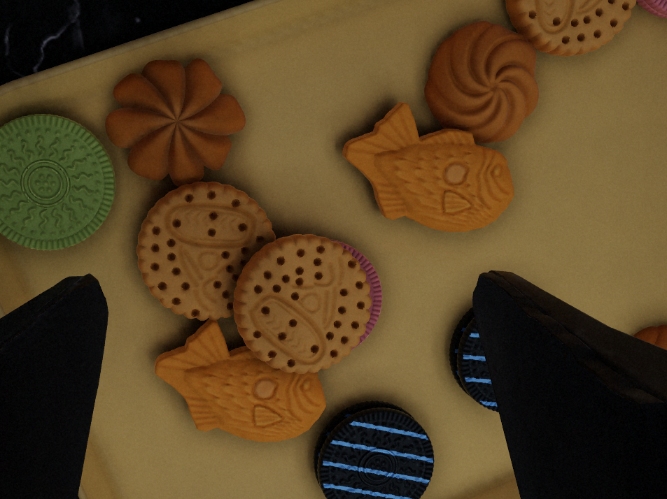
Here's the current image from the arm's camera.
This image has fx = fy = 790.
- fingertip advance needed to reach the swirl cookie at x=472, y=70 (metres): 0.13
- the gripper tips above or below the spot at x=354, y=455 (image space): above
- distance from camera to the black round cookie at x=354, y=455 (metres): 0.30
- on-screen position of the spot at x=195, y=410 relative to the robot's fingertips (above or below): below
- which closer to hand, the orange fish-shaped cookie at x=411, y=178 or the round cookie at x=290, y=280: round cookie
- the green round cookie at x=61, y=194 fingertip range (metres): 0.15
